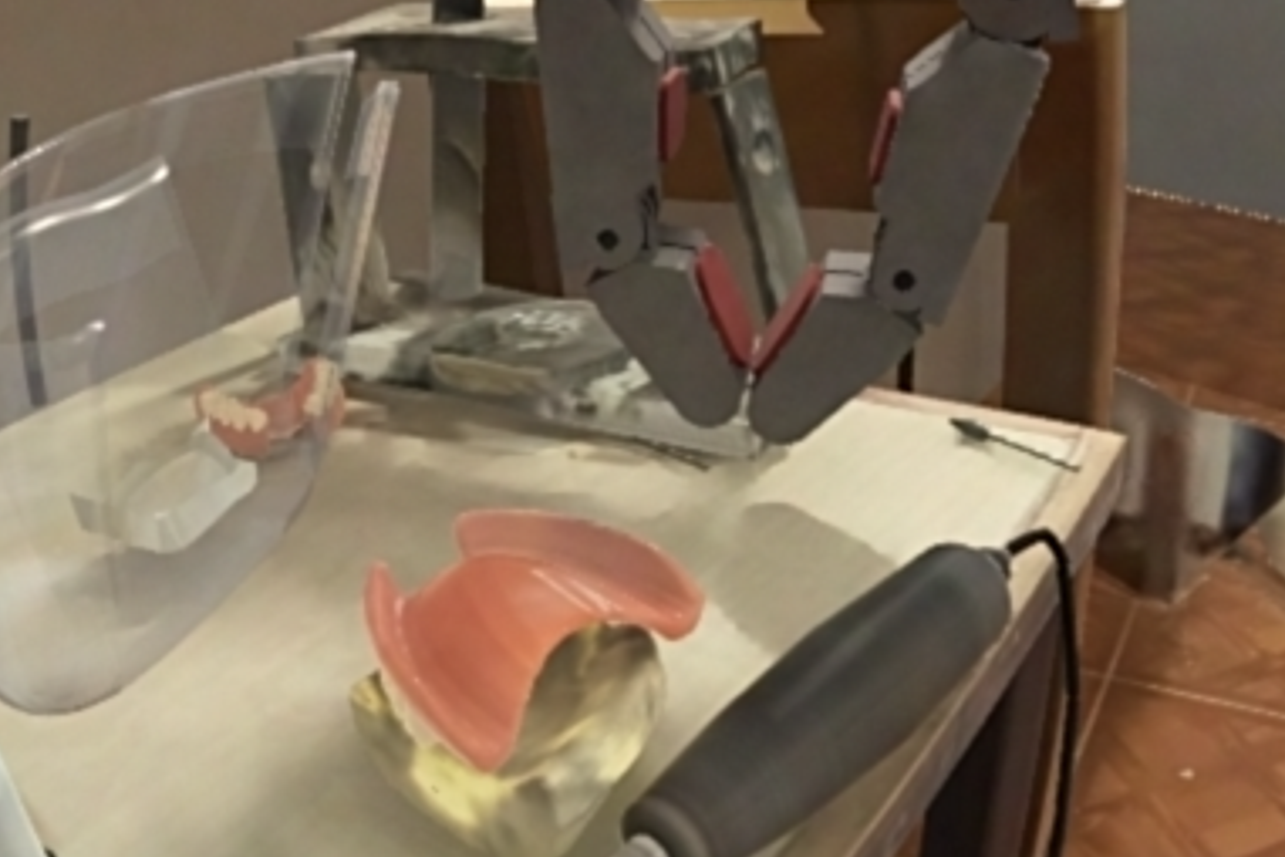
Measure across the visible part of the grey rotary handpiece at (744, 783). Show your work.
Real size ≈ 2.5 cm
Edges: (698, 730), (788, 833)
Size in pixels = sqrt((788 - 698)^2 + (833 - 730)^2) = 137 px
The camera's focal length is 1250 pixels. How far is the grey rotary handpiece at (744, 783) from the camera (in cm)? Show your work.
Depth = focal length * real size / size in pixels = 1250 * 2.5 / 137 = 22.8 cm
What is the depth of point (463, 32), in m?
0.381
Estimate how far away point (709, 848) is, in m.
0.206
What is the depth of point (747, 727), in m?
0.220
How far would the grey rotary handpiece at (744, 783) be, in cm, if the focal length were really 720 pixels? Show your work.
Depth = focal length * real size / size in pixels = 720 * 2.5 / 137 = 13.1 cm
